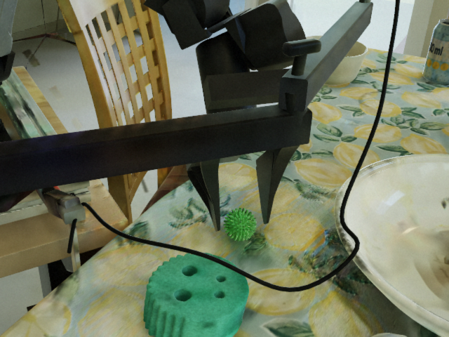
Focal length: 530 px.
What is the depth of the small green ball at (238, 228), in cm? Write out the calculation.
Actual span: about 3.8 cm
Opposite edges: (237, 241), (242, 209)
Span in pixels = sqrt((242 - 237)^2 + (241 - 209)^2) = 32 px
Depth = focal length * actual span / span in pixels = 530 * 3.8 / 32 = 62.9 cm
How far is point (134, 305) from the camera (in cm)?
52.4
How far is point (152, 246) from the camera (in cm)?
60.4
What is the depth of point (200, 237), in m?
0.623
